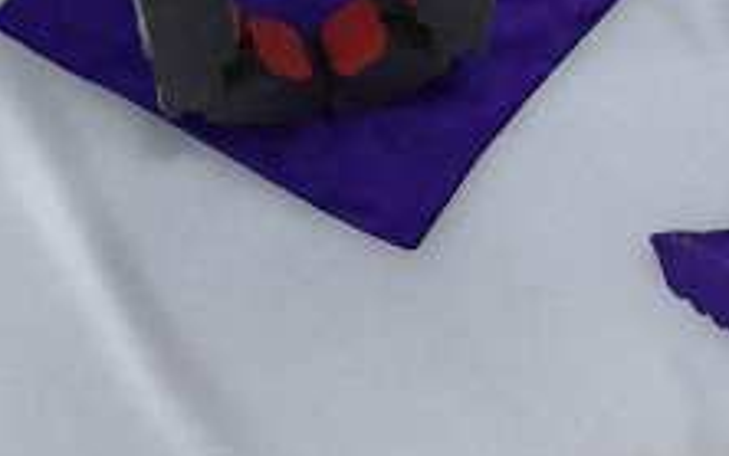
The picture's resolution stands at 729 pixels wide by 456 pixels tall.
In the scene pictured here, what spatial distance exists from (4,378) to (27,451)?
36 mm

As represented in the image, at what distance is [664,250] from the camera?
894mm

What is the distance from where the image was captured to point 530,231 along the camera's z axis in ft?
2.984

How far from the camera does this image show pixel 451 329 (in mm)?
879

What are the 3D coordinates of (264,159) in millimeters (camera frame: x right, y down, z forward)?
(-46, -31, 916)

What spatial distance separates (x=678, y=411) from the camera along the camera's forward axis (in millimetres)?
861

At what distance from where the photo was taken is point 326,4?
0.967 metres

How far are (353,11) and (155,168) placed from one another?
0.379 feet

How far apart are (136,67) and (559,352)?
24.4cm

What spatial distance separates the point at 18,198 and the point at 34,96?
0.058m

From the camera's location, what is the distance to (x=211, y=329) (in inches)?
34.37

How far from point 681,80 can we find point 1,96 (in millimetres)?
322

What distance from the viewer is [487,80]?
0.951 metres

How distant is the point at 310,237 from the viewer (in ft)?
2.959

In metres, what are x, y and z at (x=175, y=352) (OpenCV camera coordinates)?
(-0.081, 0.054, 0.864)

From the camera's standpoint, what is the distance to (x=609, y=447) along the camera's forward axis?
0.850 metres

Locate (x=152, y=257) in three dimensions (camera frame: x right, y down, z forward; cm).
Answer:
(-9.4, 1.3, 89.2)
